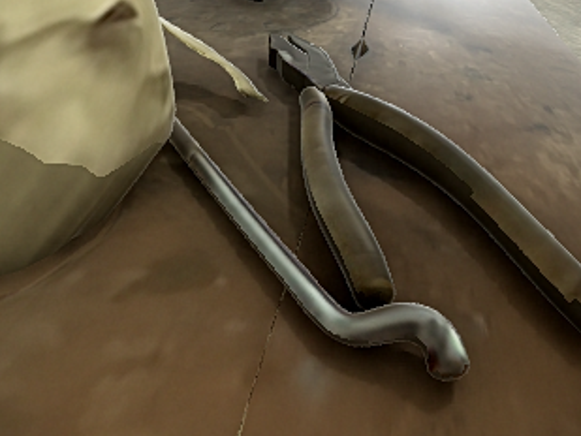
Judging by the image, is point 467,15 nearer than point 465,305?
No

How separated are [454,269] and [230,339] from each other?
72 millimetres

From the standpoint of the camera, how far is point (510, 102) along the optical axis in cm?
24.0

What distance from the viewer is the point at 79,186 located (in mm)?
123

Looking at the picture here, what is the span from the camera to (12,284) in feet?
0.385

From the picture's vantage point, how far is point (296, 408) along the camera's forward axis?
3.69 inches

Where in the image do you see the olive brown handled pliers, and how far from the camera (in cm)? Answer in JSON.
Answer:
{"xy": [354, 232], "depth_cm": 12.4}

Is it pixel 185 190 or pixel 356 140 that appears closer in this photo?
pixel 185 190

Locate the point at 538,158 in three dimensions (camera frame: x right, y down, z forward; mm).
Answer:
(112, -26, 193)

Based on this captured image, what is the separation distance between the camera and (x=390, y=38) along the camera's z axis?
31.1cm

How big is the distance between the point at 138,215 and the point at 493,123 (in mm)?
174

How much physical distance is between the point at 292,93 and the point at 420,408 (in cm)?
17.1

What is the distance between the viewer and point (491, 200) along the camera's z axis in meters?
0.141

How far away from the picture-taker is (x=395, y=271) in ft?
0.427

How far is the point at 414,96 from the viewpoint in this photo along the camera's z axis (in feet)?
0.773

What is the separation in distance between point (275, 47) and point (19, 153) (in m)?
0.156

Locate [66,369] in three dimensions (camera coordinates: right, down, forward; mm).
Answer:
(-50, 35, 99)

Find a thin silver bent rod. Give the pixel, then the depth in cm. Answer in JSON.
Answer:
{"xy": [360, 331], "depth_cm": 10.1}
